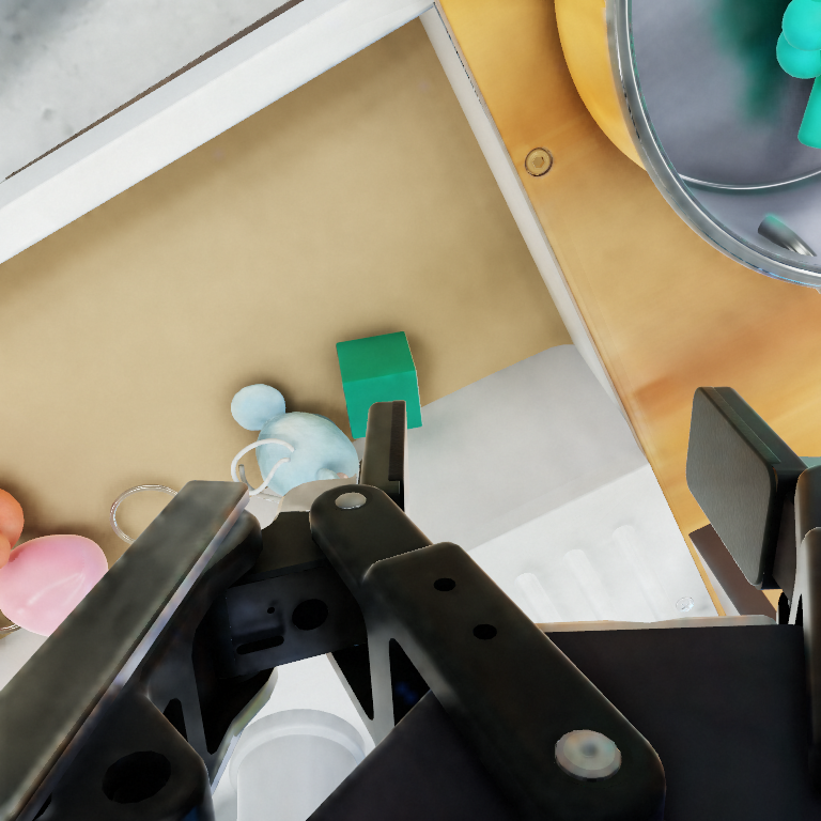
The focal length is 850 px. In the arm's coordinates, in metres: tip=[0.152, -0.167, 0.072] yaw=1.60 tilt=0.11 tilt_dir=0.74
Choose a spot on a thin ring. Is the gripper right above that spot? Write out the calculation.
Thin ring: at (112, 514)
Spot straight below the gripper: (434, 203)
Gap right in the image: about -0.144 m
Gap up in the image: about -0.128 m
Image right, in the arm's axes = (cos(yaw), sin(yaw)) = (cos(1.60), sin(1.60)) = (-0.029, 1.000)
Image up, in the arm's axes = (-sin(yaw), cos(yaw)) = (-1.000, -0.029)
Move = gap right * image right + gap up * image up = -0.144 * (-0.029, 1.000) + (-0.128) * (-1.000, -0.029) = (0.132, -0.140) m
New position = tip + move = (0.152, -0.167) + (0.132, -0.140) = (0.284, -0.307) m
Length of the move = sqrt(0.132^2 + (-0.140)^2) = 0.192 m
Lined up (within 0.02 m)? 0.192 >= 0.02, so no
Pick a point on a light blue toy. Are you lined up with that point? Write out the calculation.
Light blue toy: at (308, 447)
Spot straight below the gripper: (434, 203)
Gap right in the image: about -0.055 m
Gap up in the image: about -0.087 m
Image right, in the arm's axes = (cos(yaw), sin(yaw)) = (cos(1.60), sin(1.60)) = (-0.029, 1.000)
Image up, in the arm's axes = (-sin(yaw), cos(yaw)) = (-1.000, -0.029)
Move = gap right * image right + gap up * image up = -0.055 * (-0.029, 1.000) + (-0.087) * (-1.000, -0.029) = (0.089, -0.052) m
New position = tip + move = (0.152, -0.167) + (0.089, -0.052) = (0.241, -0.219) m
Length of the move = sqrt(0.089^2 + (-0.052)^2) = 0.103 m
Lined up (within 0.02 m)? 0.103 >= 0.02, so no
